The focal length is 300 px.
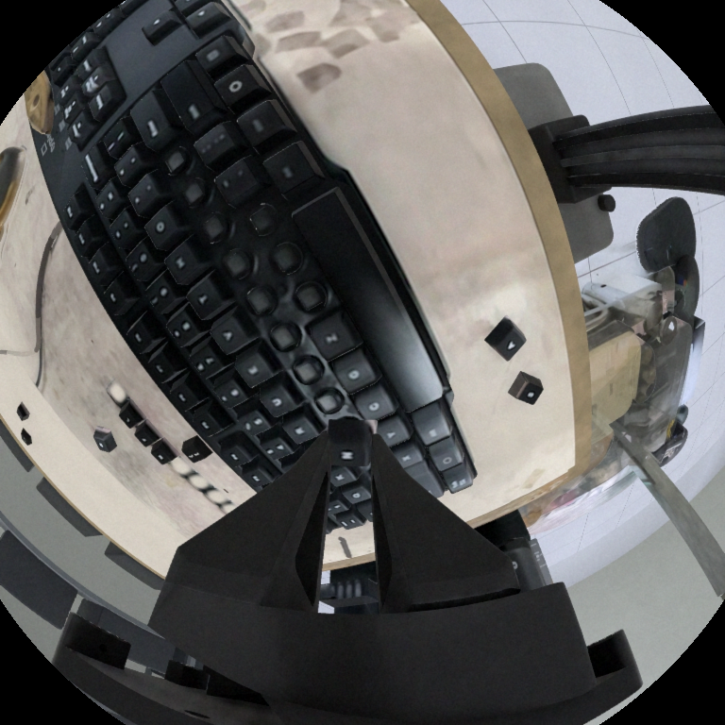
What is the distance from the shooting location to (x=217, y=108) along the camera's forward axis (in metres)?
0.078

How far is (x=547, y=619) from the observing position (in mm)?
27

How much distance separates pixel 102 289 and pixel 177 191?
69mm

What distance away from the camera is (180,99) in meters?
0.072

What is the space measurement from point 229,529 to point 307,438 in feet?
0.320

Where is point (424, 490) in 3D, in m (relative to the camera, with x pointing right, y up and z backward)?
(0.015, -0.031, -0.067)

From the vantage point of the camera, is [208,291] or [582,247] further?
[582,247]

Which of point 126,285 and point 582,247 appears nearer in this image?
point 126,285

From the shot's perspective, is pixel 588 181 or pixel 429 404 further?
pixel 588 181

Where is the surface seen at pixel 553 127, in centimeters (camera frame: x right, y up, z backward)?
(32.8, 40.3, -32.3)

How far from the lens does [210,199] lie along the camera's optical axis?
10.0 centimetres

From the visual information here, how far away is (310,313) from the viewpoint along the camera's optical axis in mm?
125

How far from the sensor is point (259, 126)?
83mm

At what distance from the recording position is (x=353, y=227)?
0.337 feet

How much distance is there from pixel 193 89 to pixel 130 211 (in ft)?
0.197

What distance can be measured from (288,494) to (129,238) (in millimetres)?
128

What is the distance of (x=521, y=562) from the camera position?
0.372 metres

